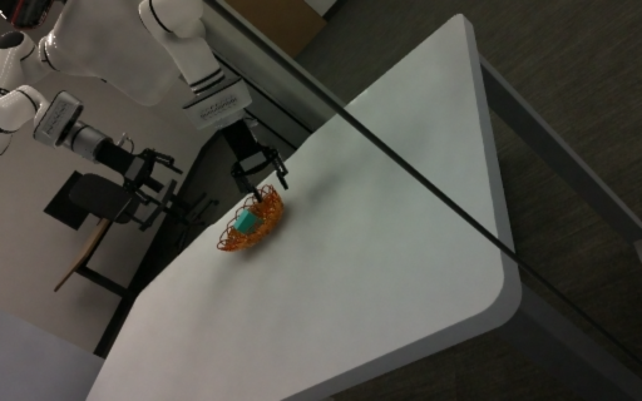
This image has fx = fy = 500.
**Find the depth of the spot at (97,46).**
110.4 centimetres

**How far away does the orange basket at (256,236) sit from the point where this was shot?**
89.1 centimetres

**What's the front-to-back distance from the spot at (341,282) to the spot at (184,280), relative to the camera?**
57.5 centimetres

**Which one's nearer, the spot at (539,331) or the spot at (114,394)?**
The spot at (539,331)

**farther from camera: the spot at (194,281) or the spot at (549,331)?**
The spot at (194,281)

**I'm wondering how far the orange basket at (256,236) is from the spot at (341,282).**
31.6 centimetres

